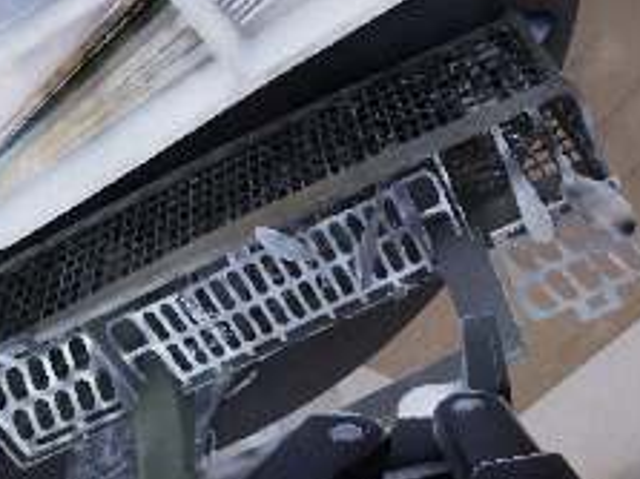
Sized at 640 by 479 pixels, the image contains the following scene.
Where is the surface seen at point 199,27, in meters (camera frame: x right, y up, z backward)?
(-0.069, 0.128, -0.535)

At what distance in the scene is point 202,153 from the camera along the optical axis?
25.28 inches

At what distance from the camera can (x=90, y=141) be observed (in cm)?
62.1

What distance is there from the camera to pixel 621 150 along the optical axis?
159.4 cm

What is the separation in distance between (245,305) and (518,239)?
7.28 inches

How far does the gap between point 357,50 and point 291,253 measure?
191 millimetres

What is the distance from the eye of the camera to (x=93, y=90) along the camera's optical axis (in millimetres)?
599

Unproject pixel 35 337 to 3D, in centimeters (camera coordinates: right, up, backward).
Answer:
(-17.8, -6.5, -56.4)

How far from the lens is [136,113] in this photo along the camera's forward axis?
2.001 feet

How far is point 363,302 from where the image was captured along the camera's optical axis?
1.800ft

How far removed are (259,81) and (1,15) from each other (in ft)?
0.492

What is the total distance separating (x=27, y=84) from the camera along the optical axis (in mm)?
592

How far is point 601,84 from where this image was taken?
1494 millimetres
